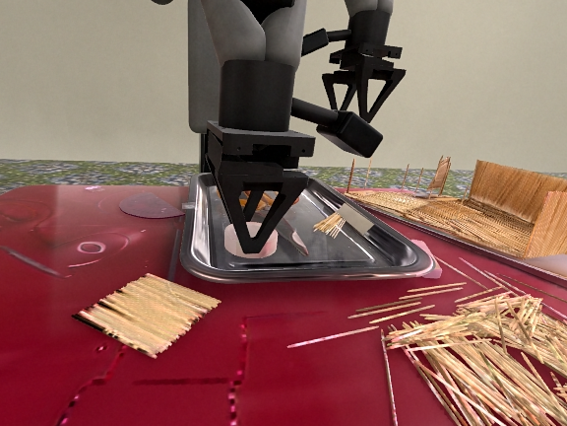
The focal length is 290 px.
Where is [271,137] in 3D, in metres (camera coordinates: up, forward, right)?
(0.049, 0.186, -0.010)

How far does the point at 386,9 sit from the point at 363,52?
80 millimetres

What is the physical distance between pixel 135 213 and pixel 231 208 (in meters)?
0.17

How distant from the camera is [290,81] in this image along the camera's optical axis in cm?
20.8

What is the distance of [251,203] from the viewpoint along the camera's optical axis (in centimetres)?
27.9

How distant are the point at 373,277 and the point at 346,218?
0.15 m

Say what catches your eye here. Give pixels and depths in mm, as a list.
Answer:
- plain stick panel (157, 312): 171 mm

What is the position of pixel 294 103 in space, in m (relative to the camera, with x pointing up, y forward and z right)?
(0.086, 0.228, 0.007)

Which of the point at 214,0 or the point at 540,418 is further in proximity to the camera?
the point at 214,0

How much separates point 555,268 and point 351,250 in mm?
181

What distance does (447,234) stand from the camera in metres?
0.35

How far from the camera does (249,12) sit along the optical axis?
19.7 cm

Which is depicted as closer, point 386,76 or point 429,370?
point 429,370

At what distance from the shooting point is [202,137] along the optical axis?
0.79 m

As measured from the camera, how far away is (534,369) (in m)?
0.17

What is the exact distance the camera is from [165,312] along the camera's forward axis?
173mm

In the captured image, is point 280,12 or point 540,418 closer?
point 540,418

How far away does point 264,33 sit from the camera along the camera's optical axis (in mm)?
198
